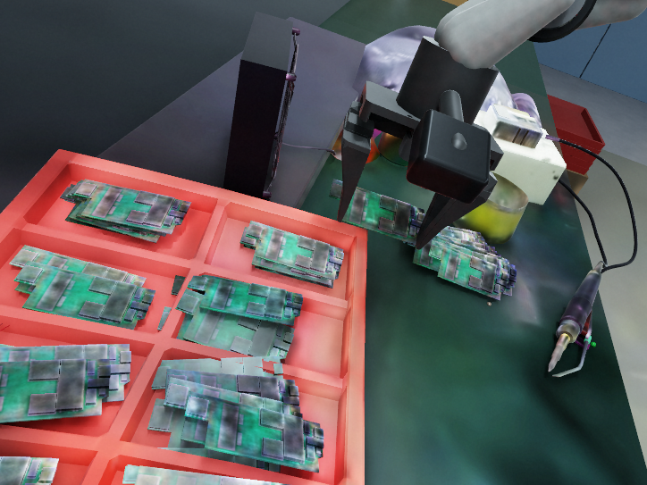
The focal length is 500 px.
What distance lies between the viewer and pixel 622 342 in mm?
1637

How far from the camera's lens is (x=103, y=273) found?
1.194ft

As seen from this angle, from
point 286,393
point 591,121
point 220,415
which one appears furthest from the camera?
point 591,121

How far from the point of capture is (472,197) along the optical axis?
0.909ft

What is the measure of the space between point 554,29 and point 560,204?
0.44 meters

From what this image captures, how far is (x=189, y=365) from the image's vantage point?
33.0 centimetres

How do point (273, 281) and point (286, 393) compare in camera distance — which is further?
point (273, 281)

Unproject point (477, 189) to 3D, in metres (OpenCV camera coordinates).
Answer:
(0.084, -0.029, 0.271)

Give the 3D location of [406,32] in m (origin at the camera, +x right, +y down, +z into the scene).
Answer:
(0.128, -0.321, 0.779)

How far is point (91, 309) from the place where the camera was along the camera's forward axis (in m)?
0.34

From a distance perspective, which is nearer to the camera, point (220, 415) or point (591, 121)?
point (220, 415)

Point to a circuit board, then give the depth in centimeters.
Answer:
(247, 438), 28.4 centimeters

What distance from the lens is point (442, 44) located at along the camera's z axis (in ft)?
1.05

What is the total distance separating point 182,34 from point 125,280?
579 millimetres

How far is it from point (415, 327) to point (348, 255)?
0.09m

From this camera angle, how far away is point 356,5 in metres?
1.23

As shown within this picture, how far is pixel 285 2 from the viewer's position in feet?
3.63

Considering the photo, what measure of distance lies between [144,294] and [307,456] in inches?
6.38

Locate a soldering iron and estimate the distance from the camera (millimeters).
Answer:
(579,305), 477 millimeters
